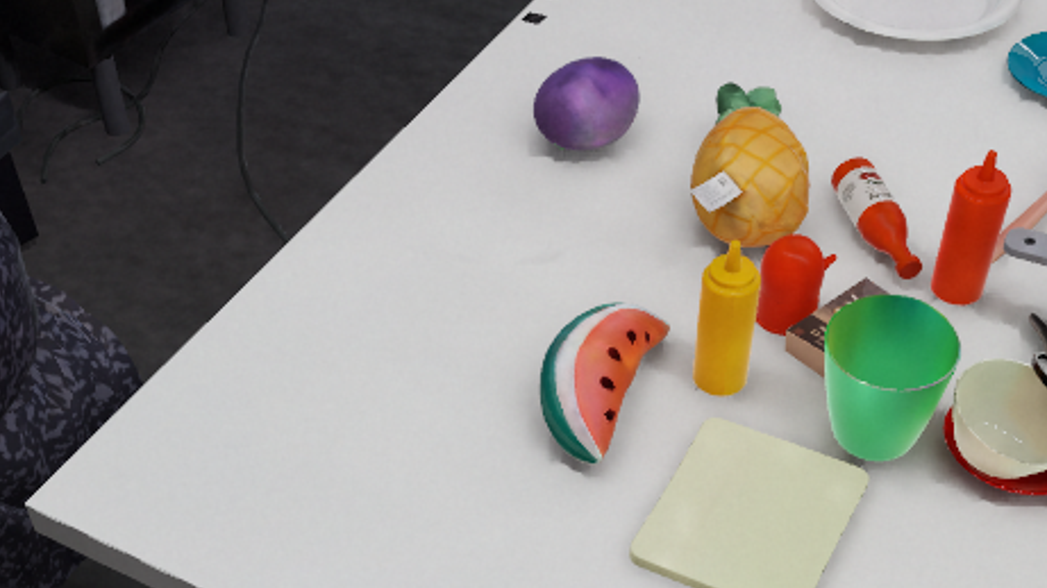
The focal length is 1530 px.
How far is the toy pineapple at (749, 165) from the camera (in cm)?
102.0
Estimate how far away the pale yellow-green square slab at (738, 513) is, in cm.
89.4
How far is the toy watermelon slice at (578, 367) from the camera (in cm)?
94.6
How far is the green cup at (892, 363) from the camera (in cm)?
92.0
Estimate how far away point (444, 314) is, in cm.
103.9
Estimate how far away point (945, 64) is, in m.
1.21
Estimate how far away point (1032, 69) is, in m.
1.20
